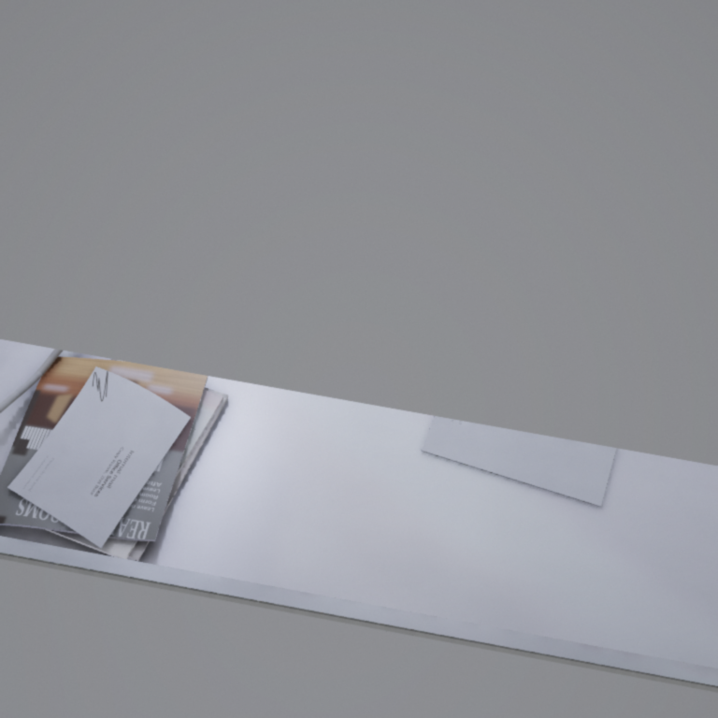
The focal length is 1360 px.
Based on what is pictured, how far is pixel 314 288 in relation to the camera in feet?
3.494

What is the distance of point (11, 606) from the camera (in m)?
1.550

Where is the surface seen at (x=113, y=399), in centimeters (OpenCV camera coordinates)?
(-31.1, 5.1, 171.6)

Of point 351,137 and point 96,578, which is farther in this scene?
point 96,578

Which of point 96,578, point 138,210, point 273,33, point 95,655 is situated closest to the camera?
point 273,33

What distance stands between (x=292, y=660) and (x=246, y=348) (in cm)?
53.1

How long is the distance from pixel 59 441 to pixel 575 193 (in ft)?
3.000

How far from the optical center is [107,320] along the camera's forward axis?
1.137 meters

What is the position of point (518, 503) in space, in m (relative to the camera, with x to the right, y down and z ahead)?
(0.199, 0.180, 1.689)

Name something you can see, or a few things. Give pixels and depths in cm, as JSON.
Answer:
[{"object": "envelope", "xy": [115, 434], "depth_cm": 168.0}, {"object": "magazine", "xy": [32, 427], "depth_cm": 168.3}, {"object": "booklet", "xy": [199, 444], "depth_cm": 170.1}]

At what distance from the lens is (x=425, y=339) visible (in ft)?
3.570

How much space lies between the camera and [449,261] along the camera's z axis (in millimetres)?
1018

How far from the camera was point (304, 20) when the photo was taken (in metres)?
0.876

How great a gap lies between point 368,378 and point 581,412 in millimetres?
178

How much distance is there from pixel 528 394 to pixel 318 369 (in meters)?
0.176

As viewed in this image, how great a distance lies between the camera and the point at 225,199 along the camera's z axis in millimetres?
1009

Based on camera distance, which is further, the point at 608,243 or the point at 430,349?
the point at 430,349

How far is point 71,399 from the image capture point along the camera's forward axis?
1716 mm
